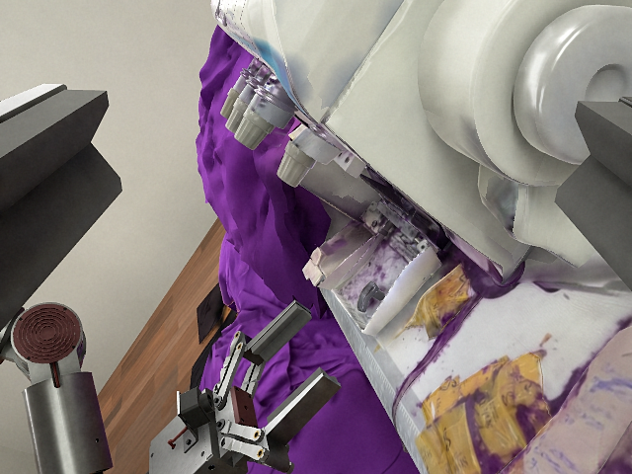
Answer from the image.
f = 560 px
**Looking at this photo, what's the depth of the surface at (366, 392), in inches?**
approx. 49.3 in

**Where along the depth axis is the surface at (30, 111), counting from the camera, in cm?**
approx. 8.6 cm

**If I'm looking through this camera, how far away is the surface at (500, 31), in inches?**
approx. 9.2 in

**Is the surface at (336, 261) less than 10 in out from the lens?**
no

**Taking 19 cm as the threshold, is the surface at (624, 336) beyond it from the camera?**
yes

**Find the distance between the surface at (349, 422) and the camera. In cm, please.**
approx. 126.3 cm

